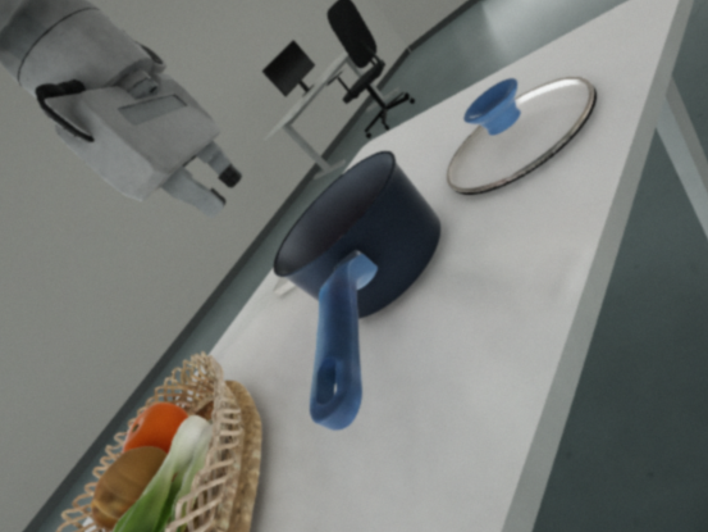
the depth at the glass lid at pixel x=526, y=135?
37.4 centimeters.
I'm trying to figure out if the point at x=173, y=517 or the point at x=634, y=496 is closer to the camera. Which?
The point at x=173, y=517.
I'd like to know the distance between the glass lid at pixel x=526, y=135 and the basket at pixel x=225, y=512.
41.9 centimeters.
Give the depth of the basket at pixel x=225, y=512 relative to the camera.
32.8 centimeters.
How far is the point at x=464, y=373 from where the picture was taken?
26.8 centimeters.
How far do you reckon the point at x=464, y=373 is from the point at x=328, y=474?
12.7 centimeters.
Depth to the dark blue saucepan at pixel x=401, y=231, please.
36.4 centimeters.
